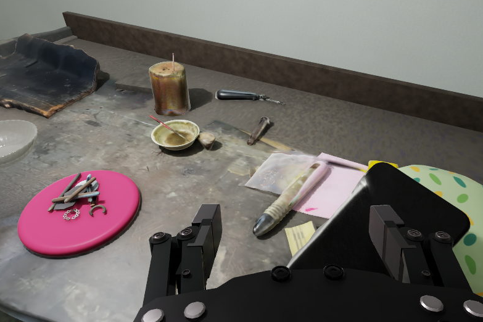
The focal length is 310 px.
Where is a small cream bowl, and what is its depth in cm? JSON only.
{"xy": [160, 136], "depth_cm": 46.7}
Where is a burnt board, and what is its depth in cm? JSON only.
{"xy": [38, 76], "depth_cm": 58.0}
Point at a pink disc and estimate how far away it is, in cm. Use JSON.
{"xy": [95, 227], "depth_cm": 33.3}
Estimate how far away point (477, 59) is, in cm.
82.6
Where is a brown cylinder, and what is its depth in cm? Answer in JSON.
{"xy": [169, 102], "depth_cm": 51.5}
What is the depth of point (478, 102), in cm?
53.0
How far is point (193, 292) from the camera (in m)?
0.085
